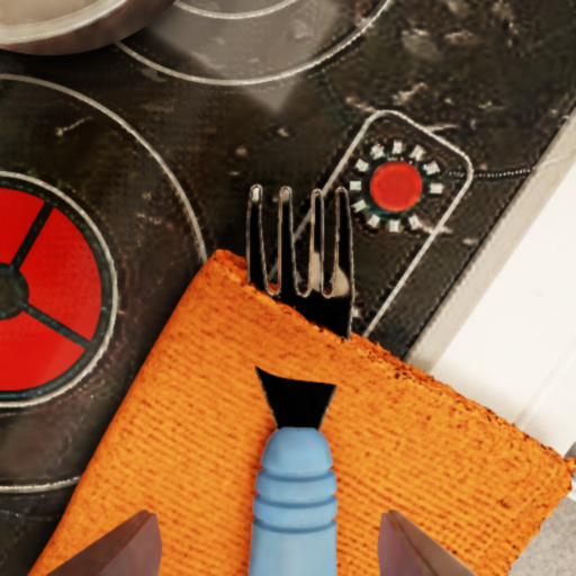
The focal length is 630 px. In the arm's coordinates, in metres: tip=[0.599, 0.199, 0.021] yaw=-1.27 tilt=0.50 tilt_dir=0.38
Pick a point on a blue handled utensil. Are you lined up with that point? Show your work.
Blue handled utensil: at (288, 455)
Spot straight below the gripper: (279, 454)
Error right in the picture ~ 0.002 m
Error up in the picture ~ 0.000 m
Picture right, in the arm's axes = (cos(yaw), sin(yaw)) = (cos(-1.27), sin(-1.27)) = (0.296, -0.955)
Picture up, in the arm's axes = (-sin(yaw), cos(yaw)) = (0.955, 0.296)
Move = error right * picture right + error up * picture up = 0.002 * (0.296, -0.955) + 0.000 * (0.955, 0.296) = (0.001, -0.002) m
New position = tip + move = (0.599, 0.199) + (0.001, -0.002) = (0.600, 0.197) m
Length of the move = sqrt(0.001**2 + (-0.002)**2) = 0.002 m
Lined up (within 0.02 m)? 0.002 < 0.02, so yes
